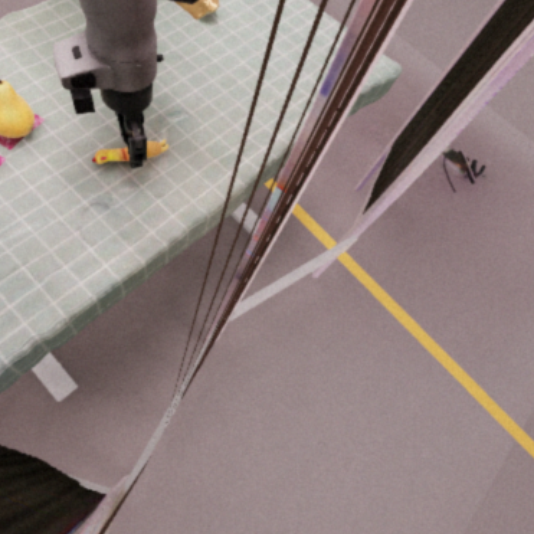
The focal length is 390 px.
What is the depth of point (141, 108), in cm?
57.1
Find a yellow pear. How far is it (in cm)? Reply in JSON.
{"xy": [5, 114], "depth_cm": 64.2}
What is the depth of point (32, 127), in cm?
68.9
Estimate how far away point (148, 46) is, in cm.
48.8
